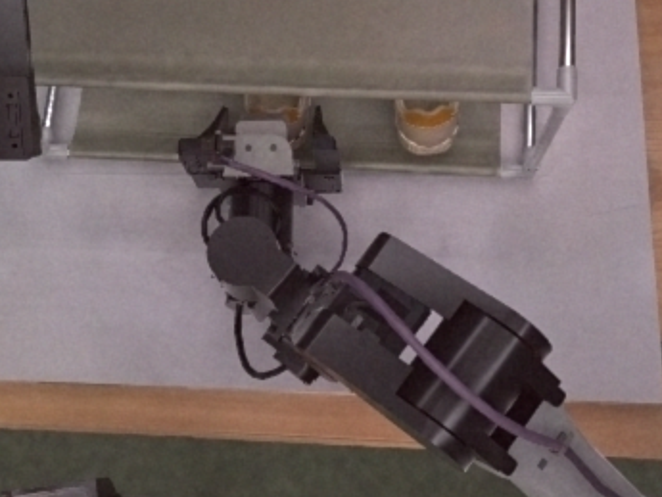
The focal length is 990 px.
depth to pixel <469, 336>:
58 centimeters
depth to pixel <471, 382>:
58 centimeters
depth to pixel <317, 419>:
93 centimeters
depth to pixel <164, 286>:
94 centimeters
depth to pixel <386, 25>:
79 centimeters
